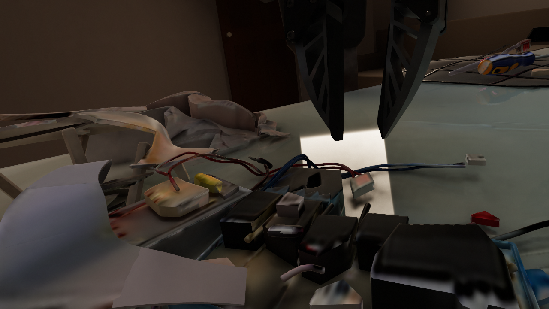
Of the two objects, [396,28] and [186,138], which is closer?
[396,28]

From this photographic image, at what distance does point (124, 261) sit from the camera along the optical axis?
104 millimetres

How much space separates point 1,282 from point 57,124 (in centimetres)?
16.8

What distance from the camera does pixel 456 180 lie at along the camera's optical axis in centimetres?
21.5

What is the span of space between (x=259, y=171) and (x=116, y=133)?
0.174 m

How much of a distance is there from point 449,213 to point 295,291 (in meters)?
0.106

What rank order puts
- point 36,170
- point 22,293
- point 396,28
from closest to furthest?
1. point 22,293
2. point 396,28
3. point 36,170

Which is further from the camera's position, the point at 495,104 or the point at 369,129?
the point at 495,104

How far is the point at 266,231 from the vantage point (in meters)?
0.140

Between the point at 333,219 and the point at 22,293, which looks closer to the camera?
the point at 22,293

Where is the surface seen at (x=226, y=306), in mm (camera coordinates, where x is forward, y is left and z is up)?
(116, 17, -52)

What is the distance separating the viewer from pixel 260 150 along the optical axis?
32.9 cm

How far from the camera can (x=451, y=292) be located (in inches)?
3.31

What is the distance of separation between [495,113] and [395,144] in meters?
0.136

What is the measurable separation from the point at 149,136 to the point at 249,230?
9.69 inches

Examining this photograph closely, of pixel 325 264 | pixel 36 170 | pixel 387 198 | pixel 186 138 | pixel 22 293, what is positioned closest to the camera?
pixel 22 293

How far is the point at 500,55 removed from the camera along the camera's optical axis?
50.3 cm

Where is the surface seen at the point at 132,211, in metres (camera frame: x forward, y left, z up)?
(0.165, 0.070, -0.028)

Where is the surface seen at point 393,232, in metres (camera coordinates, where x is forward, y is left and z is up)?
(0.111, -0.039, -0.026)

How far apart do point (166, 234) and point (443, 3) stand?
17.9 centimetres

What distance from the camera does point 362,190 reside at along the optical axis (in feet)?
0.638

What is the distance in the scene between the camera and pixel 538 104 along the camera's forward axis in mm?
357

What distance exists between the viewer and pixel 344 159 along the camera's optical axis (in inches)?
10.85
